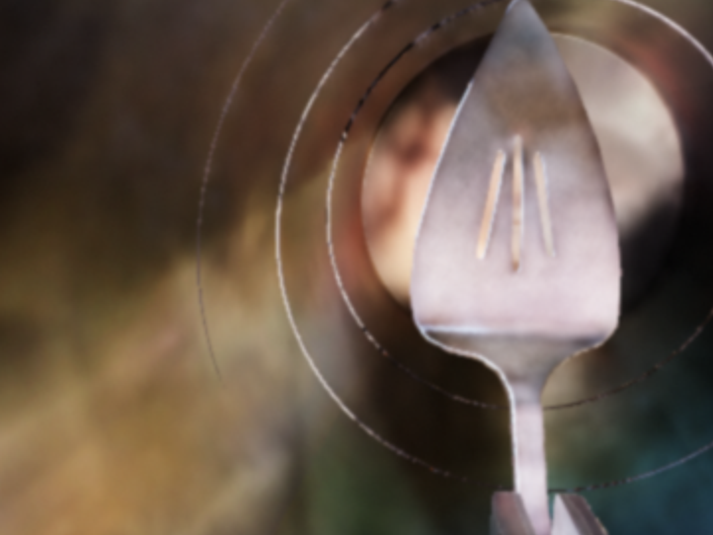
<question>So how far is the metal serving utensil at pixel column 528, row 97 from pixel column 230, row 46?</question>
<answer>approx. 9.1 cm</answer>
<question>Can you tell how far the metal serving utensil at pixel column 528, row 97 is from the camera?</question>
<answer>approx. 20.7 cm</answer>
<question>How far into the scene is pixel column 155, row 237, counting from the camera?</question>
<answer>approx. 17.4 cm</answer>
